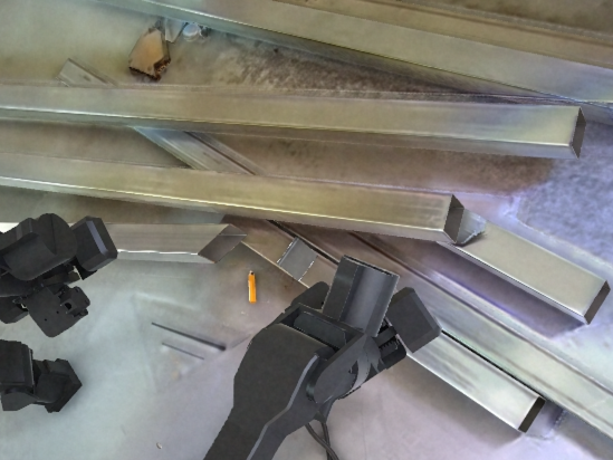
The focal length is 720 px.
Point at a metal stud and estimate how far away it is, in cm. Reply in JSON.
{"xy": [362, 212], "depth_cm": 90.6}
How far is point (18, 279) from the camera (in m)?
0.83
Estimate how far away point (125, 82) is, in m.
1.32
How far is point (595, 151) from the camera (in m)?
0.91
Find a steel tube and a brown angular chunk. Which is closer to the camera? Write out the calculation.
Steel tube: pixel (233, 113), depth ≈ 107.9 cm
Brown angular chunk: pixel (145, 49), depth ≈ 130.5 cm
Comparison: 107.9 < 130.5
Answer: steel tube
